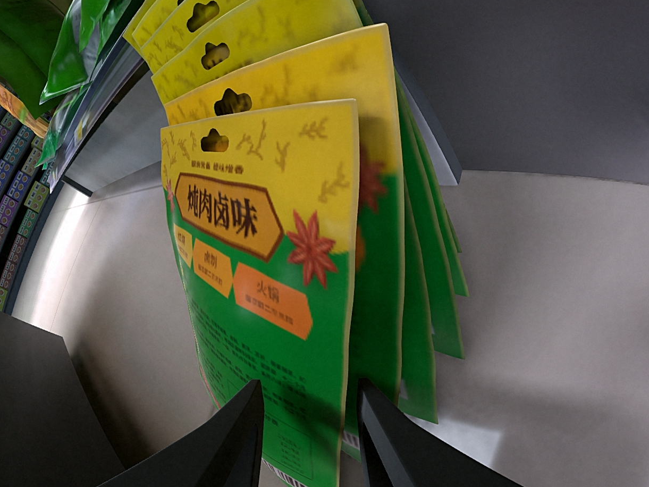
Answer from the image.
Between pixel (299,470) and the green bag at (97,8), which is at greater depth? the green bag at (97,8)
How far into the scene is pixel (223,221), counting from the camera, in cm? 11 centimetres
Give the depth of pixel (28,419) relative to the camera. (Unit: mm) 174 millimetres
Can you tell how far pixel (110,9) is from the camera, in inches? 8 inches
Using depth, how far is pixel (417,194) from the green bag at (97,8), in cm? 35 centimetres
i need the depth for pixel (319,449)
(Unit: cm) 11 centimetres
